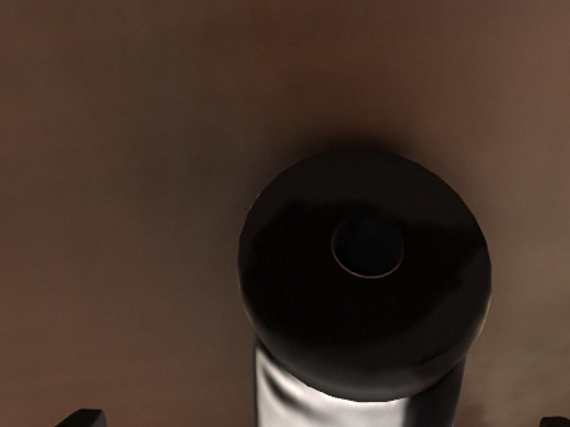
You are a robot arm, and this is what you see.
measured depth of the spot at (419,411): 102 mm
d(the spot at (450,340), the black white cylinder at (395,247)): 14 mm
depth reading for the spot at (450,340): 93 mm
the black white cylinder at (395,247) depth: 104 mm
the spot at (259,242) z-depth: 100 mm
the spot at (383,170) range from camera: 107 mm
